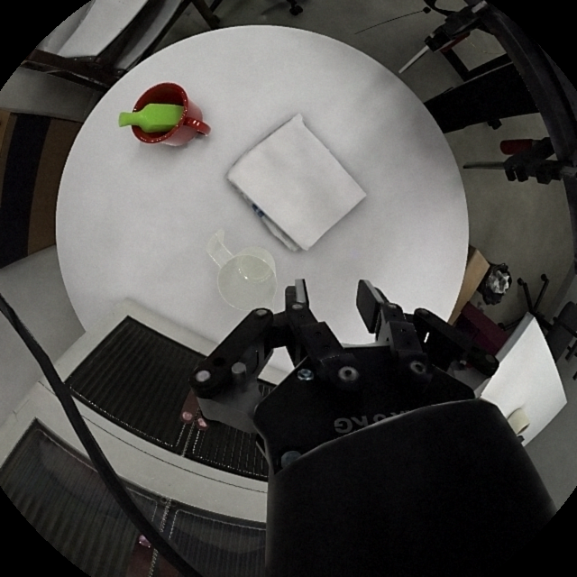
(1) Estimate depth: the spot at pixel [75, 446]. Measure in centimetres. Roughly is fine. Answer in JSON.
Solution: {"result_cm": 16}
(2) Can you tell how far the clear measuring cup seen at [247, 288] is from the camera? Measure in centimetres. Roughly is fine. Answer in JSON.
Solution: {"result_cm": 39}
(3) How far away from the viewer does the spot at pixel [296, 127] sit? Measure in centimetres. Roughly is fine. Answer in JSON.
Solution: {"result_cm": 30}
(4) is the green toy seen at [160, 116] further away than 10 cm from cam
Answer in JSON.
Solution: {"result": true}
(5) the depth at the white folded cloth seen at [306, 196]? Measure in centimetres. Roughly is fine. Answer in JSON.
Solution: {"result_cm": 33}
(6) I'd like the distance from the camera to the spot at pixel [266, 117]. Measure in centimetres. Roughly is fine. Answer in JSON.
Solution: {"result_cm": 30}
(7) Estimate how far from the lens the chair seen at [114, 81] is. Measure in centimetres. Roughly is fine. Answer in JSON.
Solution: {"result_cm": 45}
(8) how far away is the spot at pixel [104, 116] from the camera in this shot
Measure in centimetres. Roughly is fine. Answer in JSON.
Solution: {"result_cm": 28}
